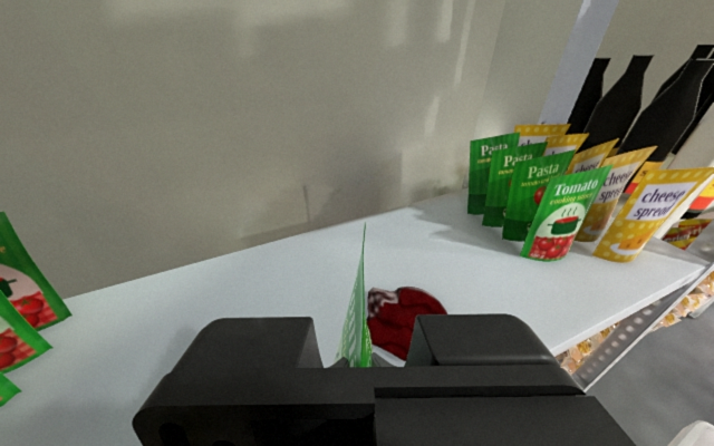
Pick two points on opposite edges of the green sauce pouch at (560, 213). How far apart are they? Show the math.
True size: about 14.7 cm
Edges: (536, 260), (582, 171)
Size in pixels = sqrt((582 - 536)^2 + (260 - 171)^2) = 100 px
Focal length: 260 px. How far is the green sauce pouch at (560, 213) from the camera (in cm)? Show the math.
Depth = focal length * true size / size in pixels = 260 * 14.7 / 100 = 38.2 cm
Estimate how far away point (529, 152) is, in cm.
44.8
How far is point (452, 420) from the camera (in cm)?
3.1
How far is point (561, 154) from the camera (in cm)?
40.5
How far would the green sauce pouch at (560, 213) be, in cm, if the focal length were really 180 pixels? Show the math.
Depth = focal length * true size / size in pixels = 180 * 14.7 / 100 = 26.5 cm
